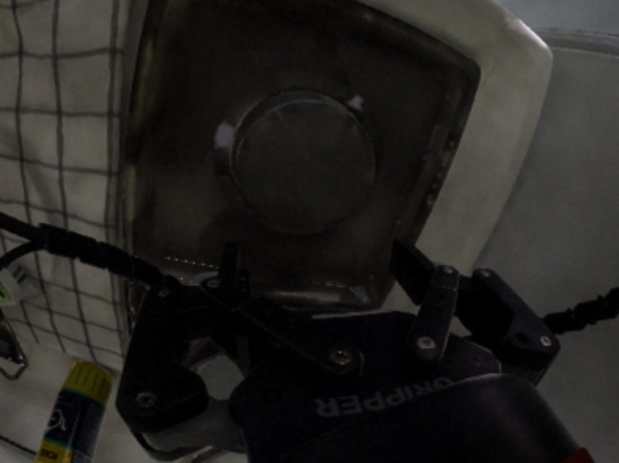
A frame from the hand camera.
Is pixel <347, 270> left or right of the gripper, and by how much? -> 0.046m to the right
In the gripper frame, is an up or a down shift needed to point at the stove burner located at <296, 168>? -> up
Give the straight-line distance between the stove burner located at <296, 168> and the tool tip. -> approx. 0.046m
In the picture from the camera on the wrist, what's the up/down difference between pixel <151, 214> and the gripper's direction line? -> 0.002m up
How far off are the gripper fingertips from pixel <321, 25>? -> approx. 0.140m
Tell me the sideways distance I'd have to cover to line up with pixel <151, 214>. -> 0.113m to the left
